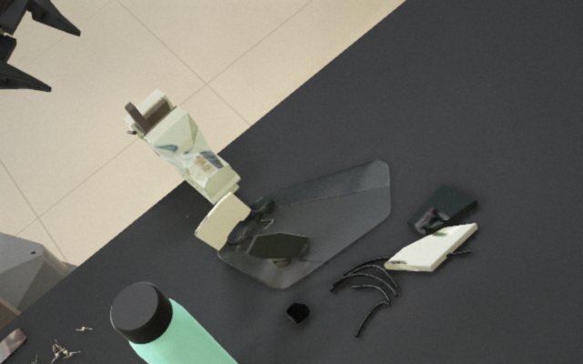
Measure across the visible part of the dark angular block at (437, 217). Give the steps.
Physical span ≈ 6.6 cm
Endpoints: (423, 234), (461, 192)
Apparent span = sqrt((461 - 423)^2 + (234 - 192)^2) = 57 px
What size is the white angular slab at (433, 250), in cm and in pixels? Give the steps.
Physical span ≈ 9.9 cm
Endpoints: (396, 270), (475, 230)
Apparent span = sqrt((475 - 396)^2 + (270 - 230)^2) = 89 px
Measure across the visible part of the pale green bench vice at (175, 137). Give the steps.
Physical span ≈ 16.3 cm
Endpoints: (137, 106), (237, 188)
Apparent span = sqrt((237 - 137)^2 + (188 - 106)^2) = 129 px
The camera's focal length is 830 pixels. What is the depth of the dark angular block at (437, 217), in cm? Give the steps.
Distance = focal length * physical span / apparent span = 830 * 6.6 / 57 = 96.1 cm
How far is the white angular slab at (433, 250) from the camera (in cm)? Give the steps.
Distance = focal length * physical span / apparent span = 830 * 9.9 / 89 = 92.3 cm
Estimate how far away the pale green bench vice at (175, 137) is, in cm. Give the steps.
Distance = focal length * physical span / apparent span = 830 * 16.3 / 129 = 104.9 cm
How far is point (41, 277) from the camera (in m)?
1.760
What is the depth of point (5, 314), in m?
1.486
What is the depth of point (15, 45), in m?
1.141
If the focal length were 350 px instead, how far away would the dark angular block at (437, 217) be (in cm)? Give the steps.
Distance = focal length * physical span / apparent span = 350 * 6.6 / 57 = 40.5 cm
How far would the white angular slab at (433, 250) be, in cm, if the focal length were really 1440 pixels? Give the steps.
Distance = focal length * physical span / apparent span = 1440 * 9.9 / 89 = 160.2 cm
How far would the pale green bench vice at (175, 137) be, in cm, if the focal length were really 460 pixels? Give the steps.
Distance = focal length * physical span / apparent span = 460 * 16.3 / 129 = 58.1 cm
